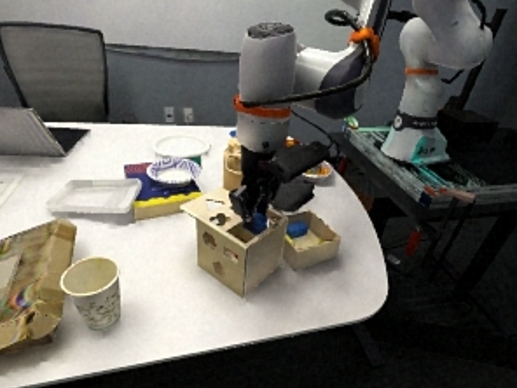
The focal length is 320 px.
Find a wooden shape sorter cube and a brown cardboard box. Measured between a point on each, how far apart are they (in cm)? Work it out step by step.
Wooden shape sorter cube: at (222, 236), depth ≈ 61.7 cm
Brown cardboard box: at (4, 296), depth ≈ 53.9 cm
Offset across the image ≈ 37.3 cm
Depth offset = 61.7 − 53.9 = 7.8 cm
Distance = √(offset across the image² + depth offset²) = √(37.3² + 7.8²) = 38.1 cm
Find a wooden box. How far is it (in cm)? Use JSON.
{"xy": [320, 252], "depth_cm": 76.0}
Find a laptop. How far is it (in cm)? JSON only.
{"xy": [20, 128], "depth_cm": 94.0}
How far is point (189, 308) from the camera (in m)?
0.633
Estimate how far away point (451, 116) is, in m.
1.204
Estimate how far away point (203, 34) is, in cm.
213.1
